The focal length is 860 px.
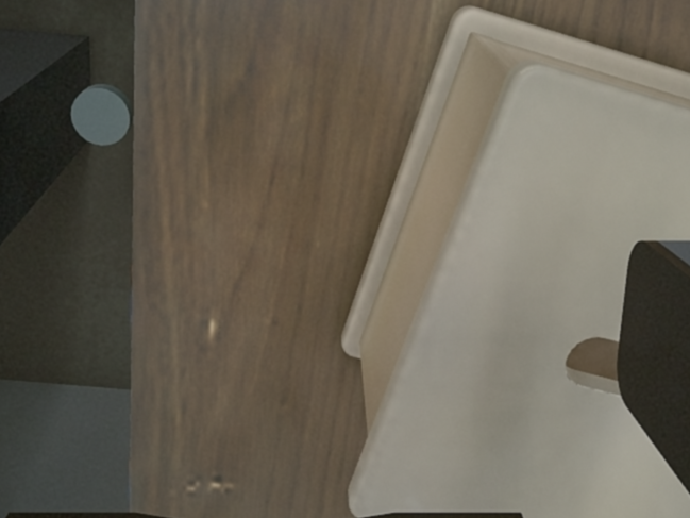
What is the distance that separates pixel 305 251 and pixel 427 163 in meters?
0.066

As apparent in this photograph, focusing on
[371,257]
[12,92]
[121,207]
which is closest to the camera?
[371,257]

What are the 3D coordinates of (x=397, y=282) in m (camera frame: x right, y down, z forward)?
(0.019, 0.009, 0.319)

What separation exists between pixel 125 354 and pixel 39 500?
289 millimetres

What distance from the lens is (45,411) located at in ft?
4.317

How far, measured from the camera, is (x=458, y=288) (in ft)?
0.779

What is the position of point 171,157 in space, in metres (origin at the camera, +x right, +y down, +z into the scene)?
(-0.068, -0.040, 0.335)

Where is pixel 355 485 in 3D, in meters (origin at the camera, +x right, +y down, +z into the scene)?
(0.003, 0.071, 0.267)

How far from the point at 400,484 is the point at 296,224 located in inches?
4.88

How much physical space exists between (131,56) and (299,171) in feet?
2.982

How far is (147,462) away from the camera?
396mm

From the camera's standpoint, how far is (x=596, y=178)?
0.225m

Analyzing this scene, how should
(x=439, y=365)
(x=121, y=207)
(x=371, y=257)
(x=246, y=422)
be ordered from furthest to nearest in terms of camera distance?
1. (x=121, y=207)
2. (x=246, y=422)
3. (x=371, y=257)
4. (x=439, y=365)

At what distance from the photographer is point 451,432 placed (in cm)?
25.8

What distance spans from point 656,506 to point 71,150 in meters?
0.976

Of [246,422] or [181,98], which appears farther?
[246,422]

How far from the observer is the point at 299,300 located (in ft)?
1.191

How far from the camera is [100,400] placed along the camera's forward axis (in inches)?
53.44

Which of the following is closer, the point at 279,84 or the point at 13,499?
the point at 279,84

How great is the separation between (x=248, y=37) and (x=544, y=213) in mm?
143

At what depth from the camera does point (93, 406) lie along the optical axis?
4.396ft

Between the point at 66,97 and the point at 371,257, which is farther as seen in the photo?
the point at 66,97

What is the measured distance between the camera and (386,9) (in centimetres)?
31.4
